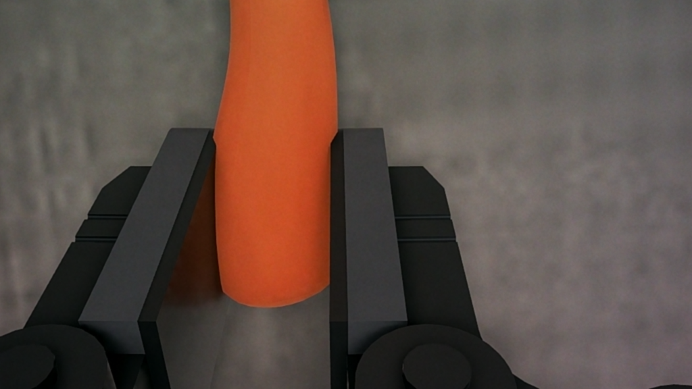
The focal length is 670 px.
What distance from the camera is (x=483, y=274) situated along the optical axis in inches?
4.66

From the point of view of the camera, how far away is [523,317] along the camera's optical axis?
0.119 metres

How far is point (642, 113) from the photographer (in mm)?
114

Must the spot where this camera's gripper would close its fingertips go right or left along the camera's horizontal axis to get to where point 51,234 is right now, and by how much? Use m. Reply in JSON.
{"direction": "left", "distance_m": 0.043}

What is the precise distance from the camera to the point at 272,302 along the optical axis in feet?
0.266

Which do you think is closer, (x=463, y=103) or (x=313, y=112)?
(x=313, y=112)

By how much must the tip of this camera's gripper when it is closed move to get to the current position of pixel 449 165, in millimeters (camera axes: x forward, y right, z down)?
(28, 26, -8)

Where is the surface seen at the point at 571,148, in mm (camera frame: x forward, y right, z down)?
(115, 38, -8)

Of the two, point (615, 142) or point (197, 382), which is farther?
point (615, 142)

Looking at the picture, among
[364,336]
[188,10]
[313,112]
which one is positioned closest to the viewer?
[364,336]

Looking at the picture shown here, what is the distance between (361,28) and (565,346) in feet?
0.218

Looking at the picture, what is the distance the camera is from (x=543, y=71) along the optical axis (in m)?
0.113

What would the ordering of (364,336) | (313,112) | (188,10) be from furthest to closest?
(188,10) → (313,112) → (364,336)

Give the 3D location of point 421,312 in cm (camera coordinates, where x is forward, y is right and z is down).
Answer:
(6.3, 0.7, 1.1)

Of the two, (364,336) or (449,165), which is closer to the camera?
(364,336)

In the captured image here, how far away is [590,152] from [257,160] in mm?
64

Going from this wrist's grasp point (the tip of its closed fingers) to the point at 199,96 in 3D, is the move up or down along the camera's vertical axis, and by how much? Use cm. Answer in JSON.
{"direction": "up", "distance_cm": 2.0}

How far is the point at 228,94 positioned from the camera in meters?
0.080

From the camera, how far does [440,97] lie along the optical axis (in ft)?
0.374

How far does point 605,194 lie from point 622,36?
0.027 metres

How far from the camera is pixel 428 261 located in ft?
0.228

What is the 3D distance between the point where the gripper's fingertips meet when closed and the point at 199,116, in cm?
3.6

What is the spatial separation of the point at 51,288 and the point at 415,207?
39 millimetres

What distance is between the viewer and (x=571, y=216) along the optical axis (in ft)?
0.382

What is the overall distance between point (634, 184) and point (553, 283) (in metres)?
0.022

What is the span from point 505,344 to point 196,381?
6.6 cm

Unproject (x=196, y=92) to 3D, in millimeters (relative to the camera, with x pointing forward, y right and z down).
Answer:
(115, -25, -17)
